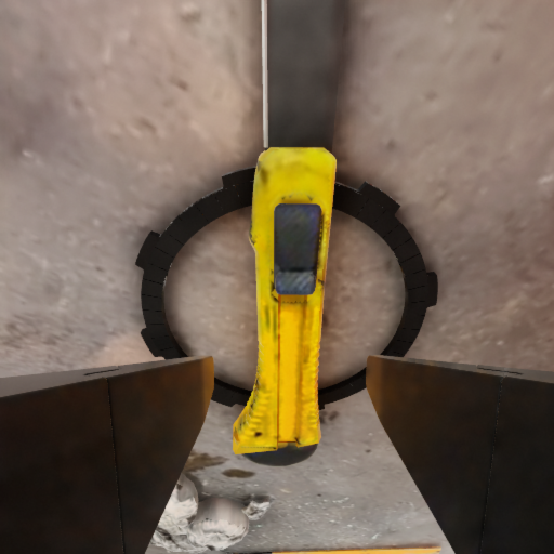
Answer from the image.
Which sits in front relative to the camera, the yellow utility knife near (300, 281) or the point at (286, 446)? Going with the yellow utility knife near (300, 281).
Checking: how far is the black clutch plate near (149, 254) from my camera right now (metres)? That's 0.114 metres.
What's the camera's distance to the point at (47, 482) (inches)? Looks like 1.4 inches.
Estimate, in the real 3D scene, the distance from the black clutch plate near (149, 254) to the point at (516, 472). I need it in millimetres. 112 millimetres
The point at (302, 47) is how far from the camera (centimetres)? The camera is 7.7 centimetres from the point at (302, 47).
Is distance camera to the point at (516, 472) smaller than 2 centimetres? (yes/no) No
